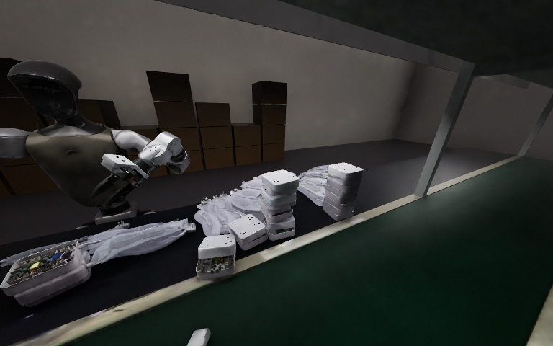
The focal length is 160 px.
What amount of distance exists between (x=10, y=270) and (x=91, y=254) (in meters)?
0.144

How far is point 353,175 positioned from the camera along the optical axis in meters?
0.611

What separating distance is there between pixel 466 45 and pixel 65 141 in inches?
48.18

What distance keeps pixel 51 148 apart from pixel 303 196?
92.9cm

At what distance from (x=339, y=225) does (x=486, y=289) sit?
385 millimetres

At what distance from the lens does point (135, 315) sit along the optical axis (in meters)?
0.362

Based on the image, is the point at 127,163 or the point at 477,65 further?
the point at 477,65

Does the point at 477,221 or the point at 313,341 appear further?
the point at 477,221

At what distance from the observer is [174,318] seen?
36.1 centimetres

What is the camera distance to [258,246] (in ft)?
1.804

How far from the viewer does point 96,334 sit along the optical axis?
0.335 metres

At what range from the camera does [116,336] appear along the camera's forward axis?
0.333m

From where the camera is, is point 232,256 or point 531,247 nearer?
point 232,256

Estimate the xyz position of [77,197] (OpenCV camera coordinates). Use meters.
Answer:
(-0.729, 0.088, 0.602)

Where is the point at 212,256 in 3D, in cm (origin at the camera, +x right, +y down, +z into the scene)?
(-17.3, 22.6, 44.7)

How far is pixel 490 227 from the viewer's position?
663 millimetres

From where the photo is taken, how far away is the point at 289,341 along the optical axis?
330mm
